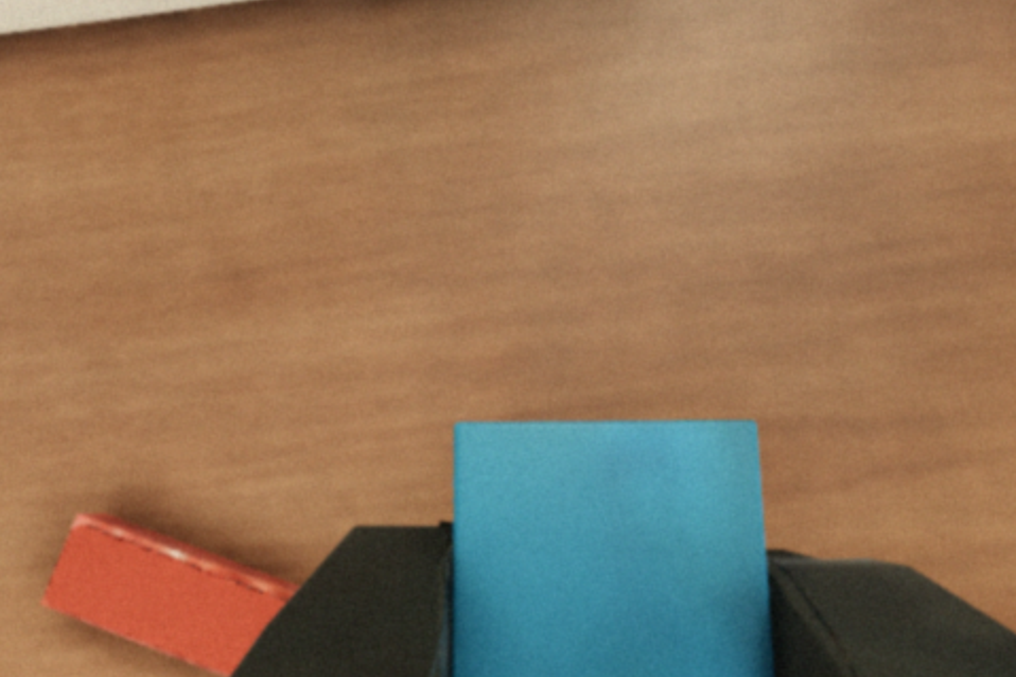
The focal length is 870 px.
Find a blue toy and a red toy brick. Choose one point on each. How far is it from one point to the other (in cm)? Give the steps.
Blue toy: pixel (605, 550), depth: about 7.9 cm
Red toy brick: pixel (211, 588), depth: about 13.7 cm
Gap in the image plane: about 5.6 cm
Depth gap = 13.7 - 7.9 = 5.8 cm
Distance = sqrt(gap in the image plane^2 + depth gap^2) = sqrt(5.6^2 + 5.8^2) = 8.1 cm
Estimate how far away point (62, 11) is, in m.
0.150
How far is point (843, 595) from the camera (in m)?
0.074
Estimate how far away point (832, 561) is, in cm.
8.3
